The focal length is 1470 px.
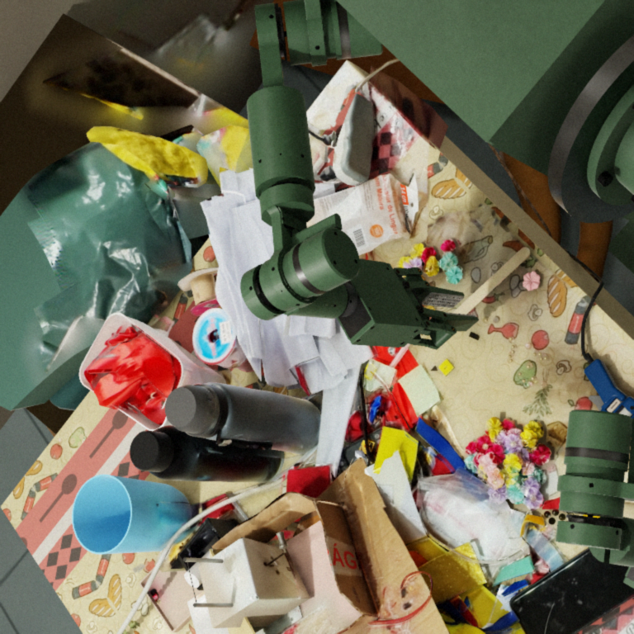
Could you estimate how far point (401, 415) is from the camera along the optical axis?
1837 millimetres

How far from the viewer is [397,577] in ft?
5.669

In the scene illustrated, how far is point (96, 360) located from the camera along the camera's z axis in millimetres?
2020

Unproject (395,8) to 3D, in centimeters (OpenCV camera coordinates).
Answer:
(5.9, -22.9, 109.7)

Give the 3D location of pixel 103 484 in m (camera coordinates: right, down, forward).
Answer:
(-0.282, 0.222, 1.951)

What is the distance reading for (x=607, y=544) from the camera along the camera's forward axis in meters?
1.256

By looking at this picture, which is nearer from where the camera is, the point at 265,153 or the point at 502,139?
the point at 502,139

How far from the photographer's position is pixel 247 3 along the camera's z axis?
9.477 ft

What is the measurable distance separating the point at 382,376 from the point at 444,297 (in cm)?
16.2

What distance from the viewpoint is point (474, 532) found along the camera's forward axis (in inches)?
69.17

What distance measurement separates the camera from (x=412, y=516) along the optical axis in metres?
1.773

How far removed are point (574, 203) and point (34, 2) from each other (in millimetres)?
1697

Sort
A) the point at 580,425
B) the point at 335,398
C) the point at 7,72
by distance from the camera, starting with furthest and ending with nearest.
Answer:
the point at 7,72 > the point at 335,398 > the point at 580,425

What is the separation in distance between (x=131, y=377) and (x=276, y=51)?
0.565 m

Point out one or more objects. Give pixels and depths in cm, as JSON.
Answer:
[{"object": "white strip", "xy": [331, 447], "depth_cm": 187.0}, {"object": "flat cardboard sheet", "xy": [374, 537], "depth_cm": 176.9}, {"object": "grey power strip", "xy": [357, 168], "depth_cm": 189.6}, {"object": "white box", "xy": [242, 570], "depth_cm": 174.7}]

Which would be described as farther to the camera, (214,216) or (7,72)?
(7,72)

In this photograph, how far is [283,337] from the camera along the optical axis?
1905 millimetres

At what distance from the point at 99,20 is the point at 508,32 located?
1.764 metres
